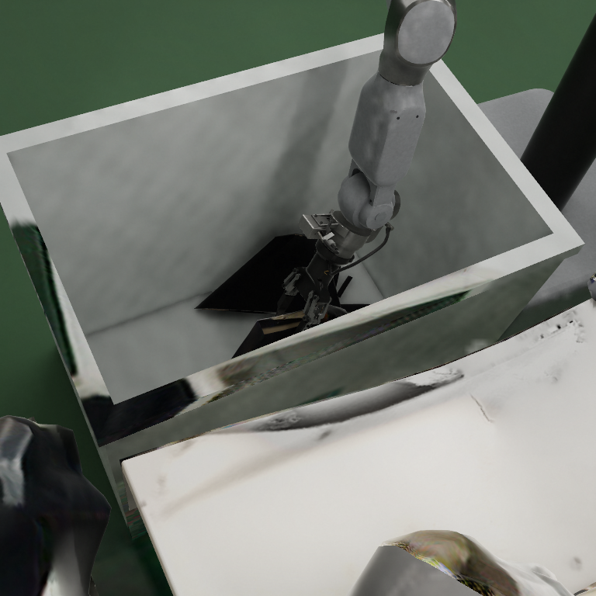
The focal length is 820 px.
1. Find the depth of the surface at <42, 163>.
[A] 4.2 feet [B] 2.1 feet [C] 8.3 feet
A
2. Estimate how far from the lens the surface at <39, 213> is.
[A] 4.5 feet [B] 2.4 feet
A
3. Tell me how far into the scene the surface at <219, 183> sits, measured from the camera.
[A] 5.0 feet [B] 9.3 feet [C] 2.7 feet
A
4. What distance separates the surface at <300, 145> from the camera?
[A] 5.1 feet [B] 24.7 feet [C] 8.6 feet [D] 14.6 feet
A
